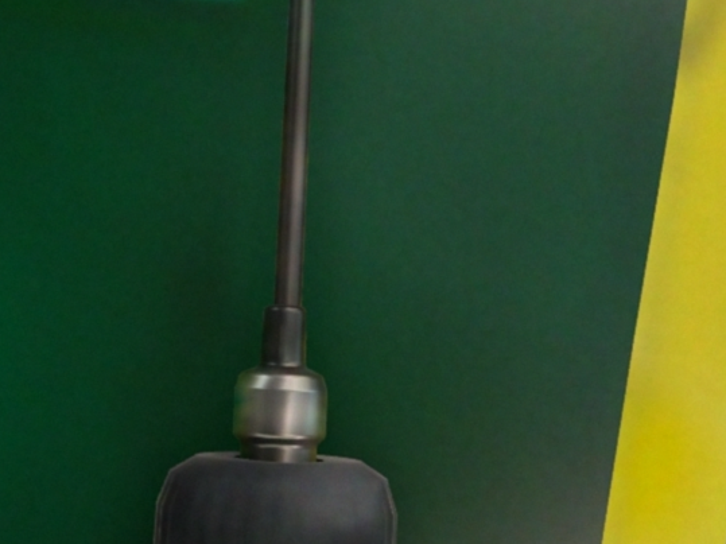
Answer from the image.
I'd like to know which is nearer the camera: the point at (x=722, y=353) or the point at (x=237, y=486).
the point at (x=237, y=486)

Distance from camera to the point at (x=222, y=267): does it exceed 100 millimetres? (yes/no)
yes

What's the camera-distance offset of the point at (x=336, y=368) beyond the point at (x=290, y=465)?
around 43 millimetres

